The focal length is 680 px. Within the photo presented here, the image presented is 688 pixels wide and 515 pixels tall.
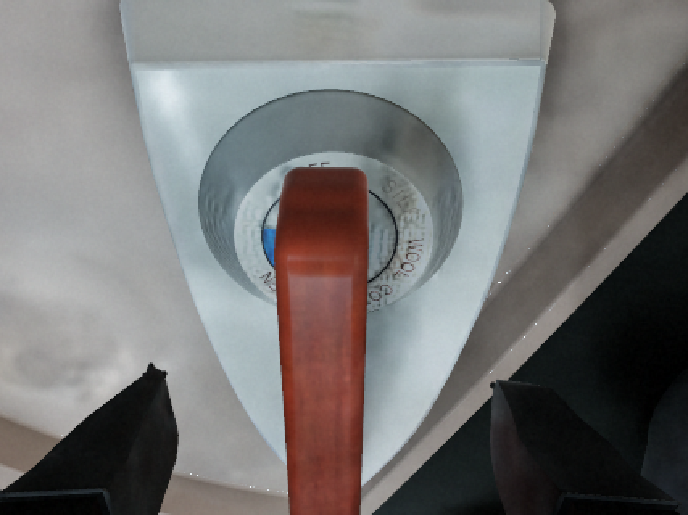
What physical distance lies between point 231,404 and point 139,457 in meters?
0.09

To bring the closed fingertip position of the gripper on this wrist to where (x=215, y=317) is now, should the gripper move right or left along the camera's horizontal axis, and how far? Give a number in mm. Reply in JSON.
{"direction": "left", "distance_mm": 24}

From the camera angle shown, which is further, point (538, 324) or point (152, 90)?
point (538, 324)

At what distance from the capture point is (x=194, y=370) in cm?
18.1

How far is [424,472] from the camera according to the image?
210 millimetres

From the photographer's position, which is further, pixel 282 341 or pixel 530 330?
pixel 530 330

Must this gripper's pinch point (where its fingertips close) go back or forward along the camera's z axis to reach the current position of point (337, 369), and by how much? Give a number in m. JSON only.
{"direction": "back", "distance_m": 0.034}

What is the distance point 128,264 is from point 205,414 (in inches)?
2.13

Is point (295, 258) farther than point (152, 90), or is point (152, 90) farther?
point (152, 90)

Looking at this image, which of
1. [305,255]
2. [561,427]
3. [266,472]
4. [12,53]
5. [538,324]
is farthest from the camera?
[266,472]

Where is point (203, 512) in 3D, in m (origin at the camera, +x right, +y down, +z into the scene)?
(-0.042, 0.077, 0.204)

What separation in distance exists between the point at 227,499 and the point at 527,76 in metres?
0.16

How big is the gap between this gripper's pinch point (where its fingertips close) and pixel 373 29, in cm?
6.3

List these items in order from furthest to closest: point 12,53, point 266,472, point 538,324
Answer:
point 266,472 → point 538,324 → point 12,53

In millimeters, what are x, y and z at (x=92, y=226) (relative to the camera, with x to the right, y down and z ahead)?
(-57, -7, 154)

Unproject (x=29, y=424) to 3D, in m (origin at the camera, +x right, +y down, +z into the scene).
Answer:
(-0.090, 0.048, 0.192)

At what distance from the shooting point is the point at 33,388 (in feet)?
0.60

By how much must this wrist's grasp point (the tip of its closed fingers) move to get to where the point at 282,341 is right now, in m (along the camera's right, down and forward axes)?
(-0.005, -0.015, -0.035)

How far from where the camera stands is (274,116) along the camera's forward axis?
0.11 metres

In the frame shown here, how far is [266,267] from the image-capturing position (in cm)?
11.8

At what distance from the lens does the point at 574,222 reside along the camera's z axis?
0.15 meters

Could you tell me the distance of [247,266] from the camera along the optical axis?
0.387 feet

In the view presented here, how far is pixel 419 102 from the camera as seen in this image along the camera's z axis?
0.11 m

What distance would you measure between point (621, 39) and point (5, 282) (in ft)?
0.48

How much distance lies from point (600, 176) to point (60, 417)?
0.16m

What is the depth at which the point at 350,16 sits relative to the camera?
0.12 meters

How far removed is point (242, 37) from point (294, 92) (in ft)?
0.04
